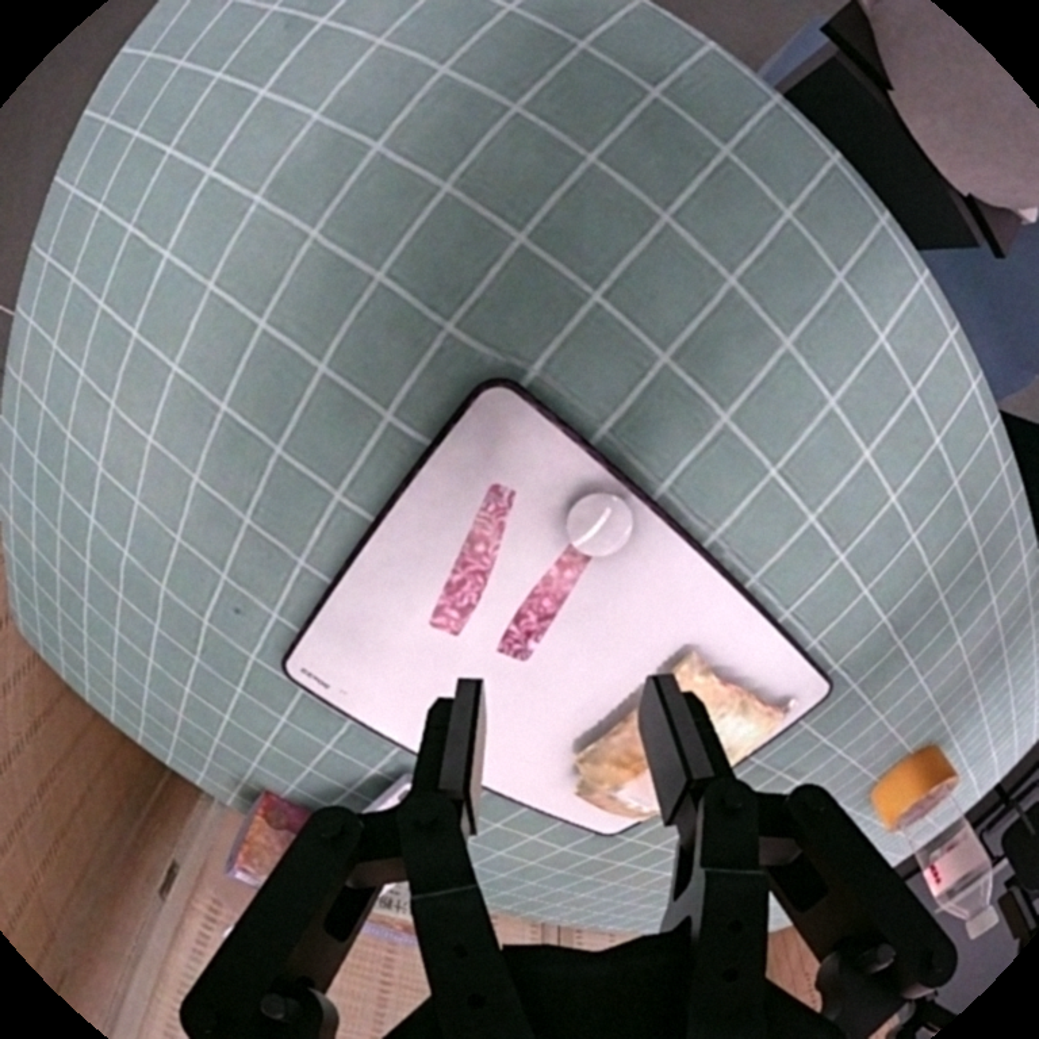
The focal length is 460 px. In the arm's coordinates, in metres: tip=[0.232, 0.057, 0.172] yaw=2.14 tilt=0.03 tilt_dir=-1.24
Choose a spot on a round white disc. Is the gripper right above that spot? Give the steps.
Round white disc: at (608, 518)
Spot straight below the gripper: (553, 544)
Gap right in the picture ≈ 0.022 m
Gap up in the picture ≈ 0.018 m
Picture right, in the arm's axes = (cos(yaw), sin(yaw)) = (cos(2.14), sin(2.14)) = (-0.539, 0.842)
Picture up, in the arm's axes = (-sin(yaw), cos(yaw)) = (-0.842, -0.539)
Move = gap right × picture right + gap up × picture up = 0.022 × (-0.539, 0.842) + 0.018 × (-0.842, -0.539) = (-0.027, 0.009) m
Goal = tip + move = (0.232, 0.057) + (-0.027, 0.009) = (0.205, 0.066) m
Distance to move = √((-0.027)² + 0.009²) = 0.028 m
Lined up (within 0.02 m)? 0.028 ≥ 0.02, so no
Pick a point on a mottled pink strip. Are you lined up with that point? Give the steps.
Mottled pink strip: at (497, 514)
Spot straight below the gripper: (553, 544)
Gap right in the picture ≈ -0.025 m
Gap up in the picture ≈ 0.015 m
Picture right, in the arm's axes = (cos(yaw), sin(yaw)) = (cos(2.14), sin(2.14)) = (-0.539, 0.842)
Picture up, in the arm's axes = (-sin(yaw), cos(yaw)) = (-0.842, -0.539)
Move = gap right × picture right + gap up × picture up = -0.025 × (-0.539, 0.842) + 0.015 × (-0.842, -0.539) = (0.001, -0.029) m
Goal = tip + move = (0.232, 0.057) + (0.001, -0.029) = (0.233, 0.028) m
Distance to move = √(0.001² + (-0.029)²) = 0.029 m
Lined up (within 0.02 m)? 0.029 ≥ 0.02, so no
